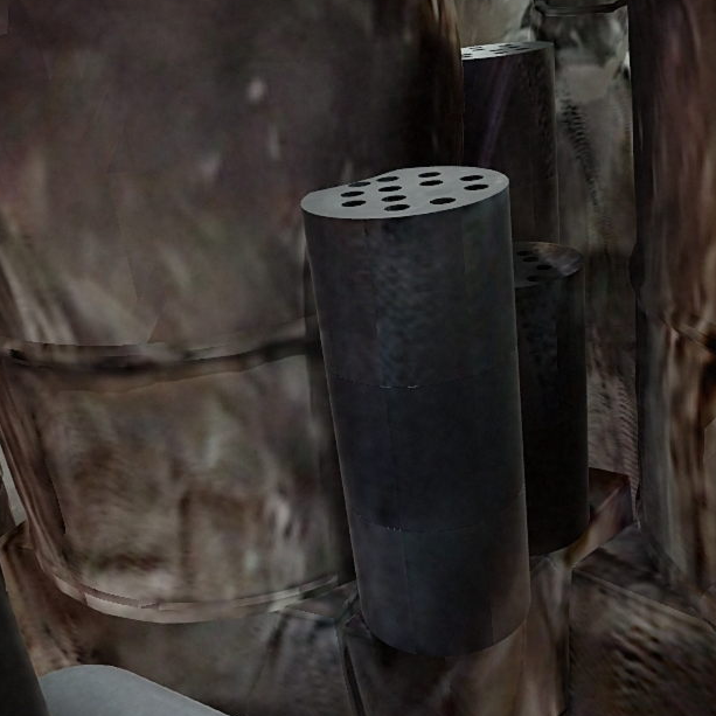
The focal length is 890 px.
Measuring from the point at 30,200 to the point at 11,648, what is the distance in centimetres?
28.1

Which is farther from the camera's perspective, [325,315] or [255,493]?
[255,493]

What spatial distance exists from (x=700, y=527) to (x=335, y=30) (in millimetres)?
343

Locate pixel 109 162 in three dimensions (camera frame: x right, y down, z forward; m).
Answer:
(-0.129, -0.101, 0.468)

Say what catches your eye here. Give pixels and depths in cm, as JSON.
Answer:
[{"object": "dark grey honeycomb briquette", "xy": [421, 305], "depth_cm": 44.1}]

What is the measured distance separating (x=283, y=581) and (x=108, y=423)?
155mm

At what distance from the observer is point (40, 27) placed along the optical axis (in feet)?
1.444

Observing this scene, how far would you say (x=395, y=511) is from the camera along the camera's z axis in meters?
0.494

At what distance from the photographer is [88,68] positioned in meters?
0.448

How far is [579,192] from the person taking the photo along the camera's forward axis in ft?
2.699

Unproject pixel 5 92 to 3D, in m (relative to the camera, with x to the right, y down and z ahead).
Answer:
(-0.180, -0.135, 0.460)

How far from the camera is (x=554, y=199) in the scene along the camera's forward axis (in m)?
0.750

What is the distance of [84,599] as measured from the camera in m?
0.617

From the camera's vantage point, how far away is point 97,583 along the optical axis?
0.603 metres

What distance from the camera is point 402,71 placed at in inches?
20.00

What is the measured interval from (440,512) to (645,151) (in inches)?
9.09

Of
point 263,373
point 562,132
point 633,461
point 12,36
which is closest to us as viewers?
point 12,36

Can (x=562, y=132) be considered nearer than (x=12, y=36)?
No
